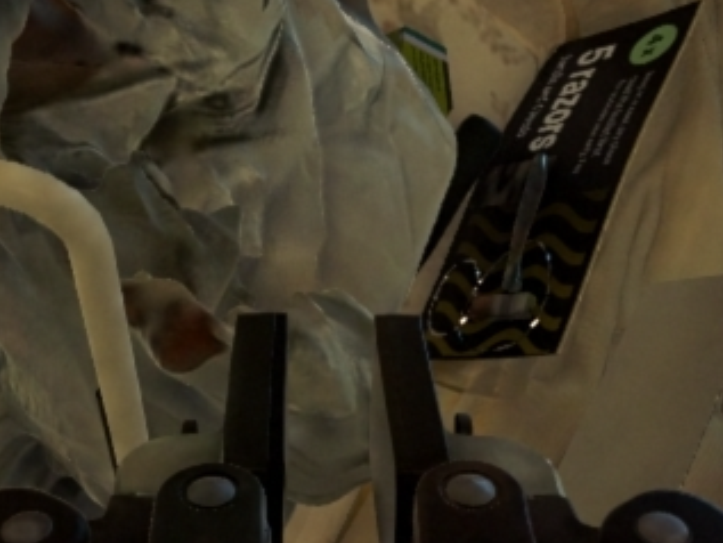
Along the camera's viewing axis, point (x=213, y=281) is 16 in out.
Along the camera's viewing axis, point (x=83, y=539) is 5 in out.
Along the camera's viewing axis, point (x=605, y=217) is 22 in out.
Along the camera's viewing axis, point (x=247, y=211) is 19 in out.
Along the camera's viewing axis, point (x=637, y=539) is 5 in out.
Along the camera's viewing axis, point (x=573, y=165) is 24 in out.
